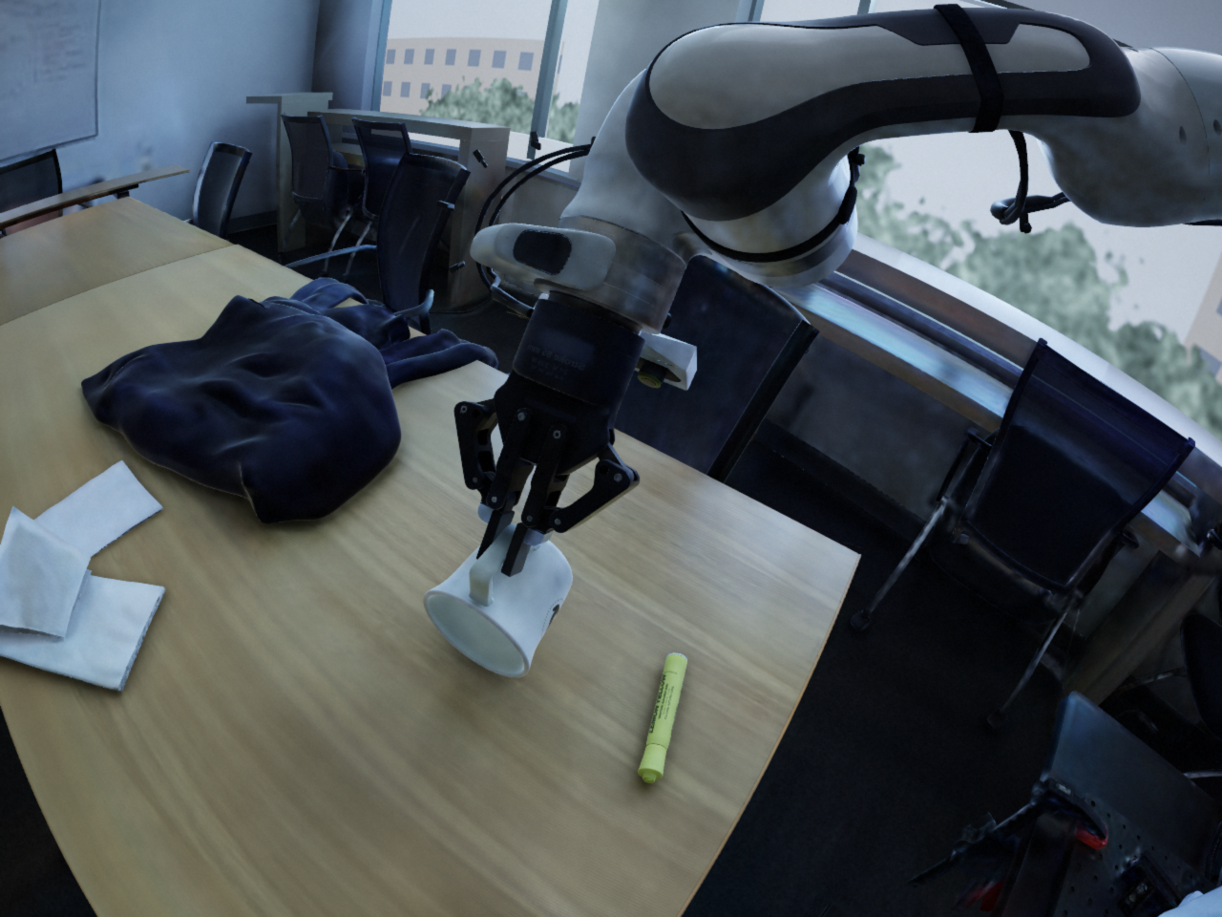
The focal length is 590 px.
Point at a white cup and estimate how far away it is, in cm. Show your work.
Position in the image: (494, 633)
Opposite edges: (454, 572), (551, 622)
Size in the image = √((551 - 454)² + (622 - 572)²) = 109 px
True size ≈ 8.1 cm
Distance = focal length × true size / size in the image = 590 × 8.1 / 109 = 43.8 cm
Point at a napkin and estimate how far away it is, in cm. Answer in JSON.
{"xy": [40, 575], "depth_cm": 35.6}
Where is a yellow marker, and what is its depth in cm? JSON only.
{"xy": [675, 677], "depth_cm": 45.7}
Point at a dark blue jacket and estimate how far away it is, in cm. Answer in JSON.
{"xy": [292, 392], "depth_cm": 59.4}
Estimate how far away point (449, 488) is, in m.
0.625
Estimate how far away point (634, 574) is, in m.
0.572
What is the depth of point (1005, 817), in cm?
105.0
